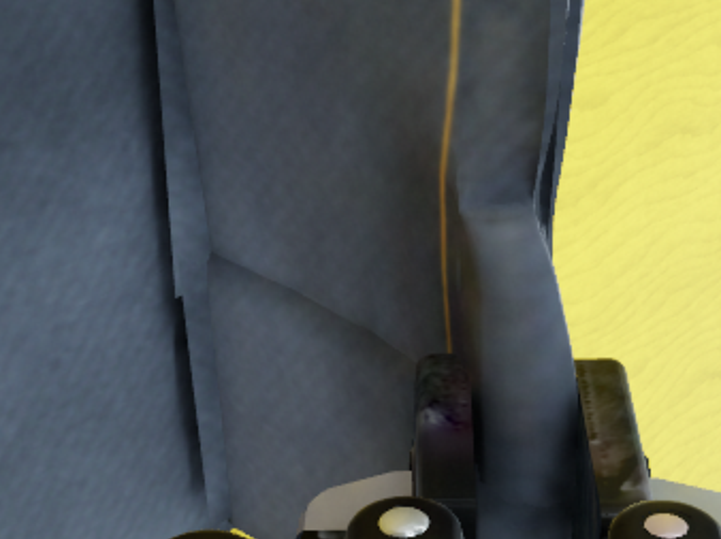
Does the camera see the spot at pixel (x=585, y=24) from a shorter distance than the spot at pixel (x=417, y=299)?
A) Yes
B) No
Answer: B
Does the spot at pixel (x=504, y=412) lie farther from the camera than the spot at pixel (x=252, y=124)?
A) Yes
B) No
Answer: B
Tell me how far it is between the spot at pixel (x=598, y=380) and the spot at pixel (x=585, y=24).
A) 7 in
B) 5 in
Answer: A
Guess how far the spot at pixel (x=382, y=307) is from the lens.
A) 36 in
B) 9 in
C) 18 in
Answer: B
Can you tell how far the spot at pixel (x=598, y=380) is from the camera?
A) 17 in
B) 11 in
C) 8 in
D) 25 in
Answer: C
